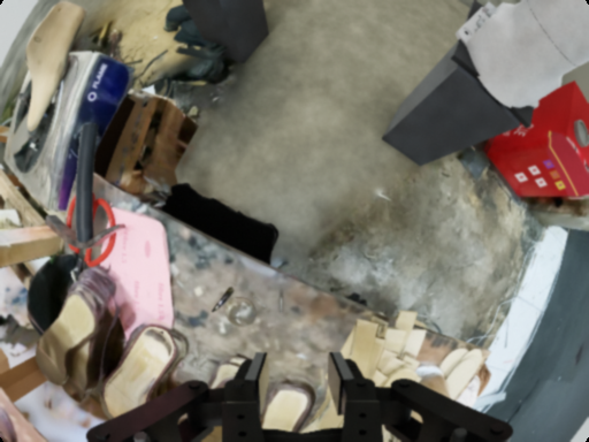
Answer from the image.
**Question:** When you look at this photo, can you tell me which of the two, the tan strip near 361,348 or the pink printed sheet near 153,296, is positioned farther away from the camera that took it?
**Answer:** The pink printed sheet

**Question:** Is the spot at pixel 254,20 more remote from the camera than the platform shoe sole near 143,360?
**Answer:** Yep

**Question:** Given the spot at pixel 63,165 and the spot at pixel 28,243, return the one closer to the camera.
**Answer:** The spot at pixel 28,243

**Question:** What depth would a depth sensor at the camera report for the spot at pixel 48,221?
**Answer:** 24.5 centimetres

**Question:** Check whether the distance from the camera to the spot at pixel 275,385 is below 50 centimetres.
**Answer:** Yep

